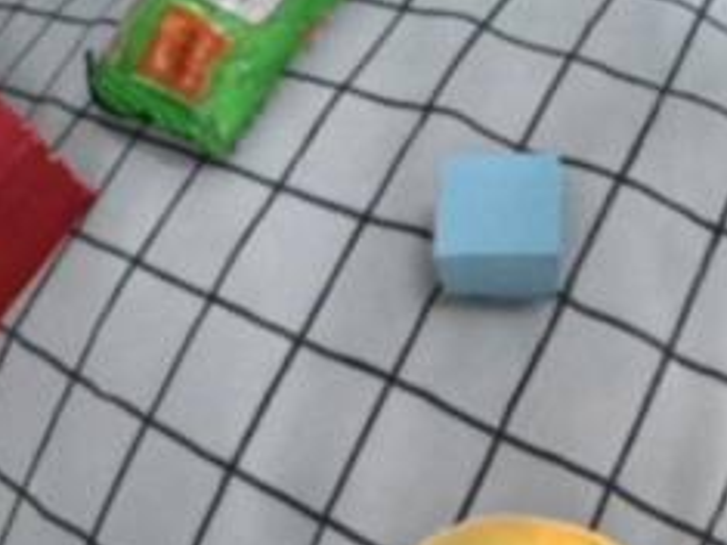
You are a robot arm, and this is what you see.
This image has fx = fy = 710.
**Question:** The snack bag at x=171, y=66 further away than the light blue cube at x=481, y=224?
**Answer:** yes

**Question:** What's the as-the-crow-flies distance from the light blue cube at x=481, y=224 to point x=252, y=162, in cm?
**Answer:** I'd say 10.7 centimetres.

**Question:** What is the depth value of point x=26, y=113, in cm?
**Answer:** About 32.3 centimetres from the camera.

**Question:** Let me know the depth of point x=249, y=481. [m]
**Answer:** I'd estimate 0.221 metres.

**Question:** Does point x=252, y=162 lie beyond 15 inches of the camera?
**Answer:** no

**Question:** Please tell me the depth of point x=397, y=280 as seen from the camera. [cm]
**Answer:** Point x=397, y=280 sits about 23.1 centimetres away.

